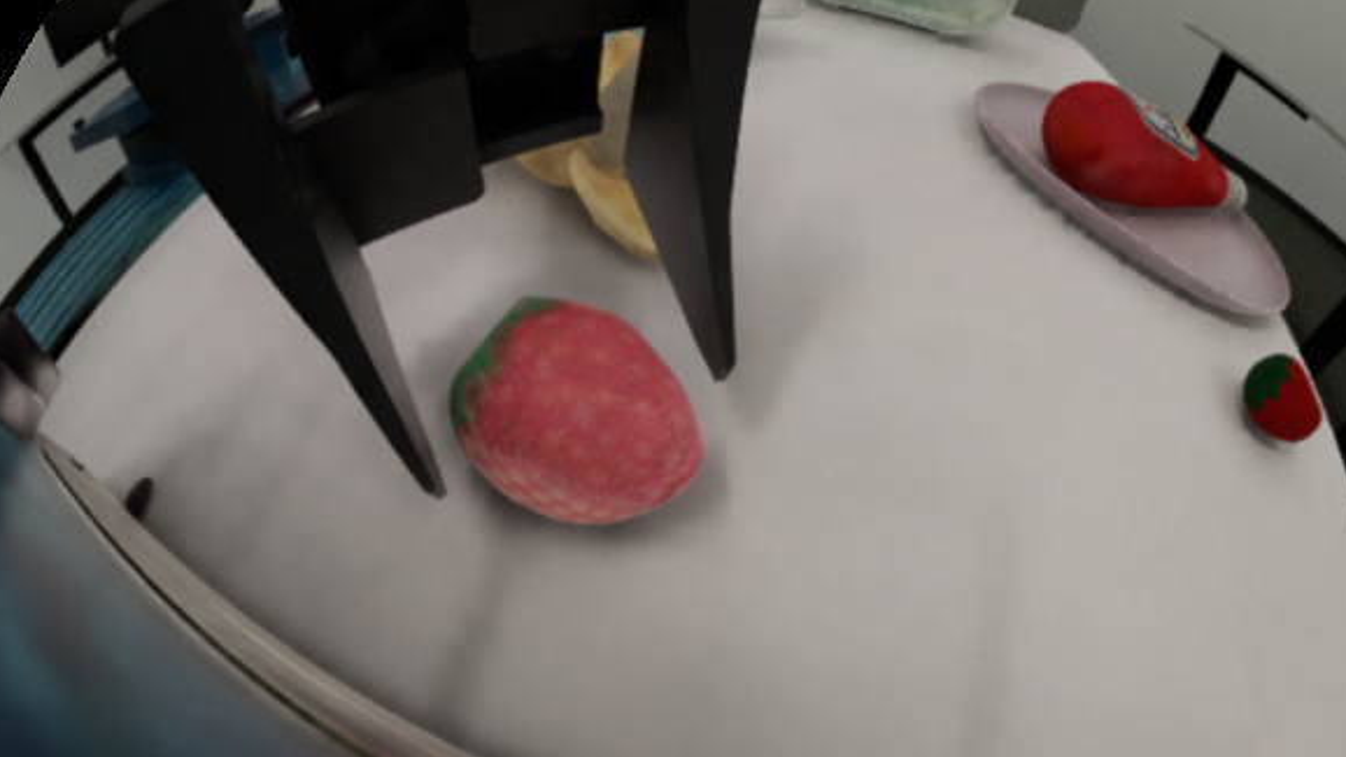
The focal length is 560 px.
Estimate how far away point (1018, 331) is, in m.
0.20
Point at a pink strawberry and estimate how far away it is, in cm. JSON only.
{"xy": [604, 390], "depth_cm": 11.2}
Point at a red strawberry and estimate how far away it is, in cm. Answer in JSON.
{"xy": [1293, 406], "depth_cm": 15.5}
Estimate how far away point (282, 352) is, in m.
0.17
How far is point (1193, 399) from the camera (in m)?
0.19
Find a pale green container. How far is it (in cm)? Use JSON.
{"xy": [951, 5], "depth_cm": 38.8}
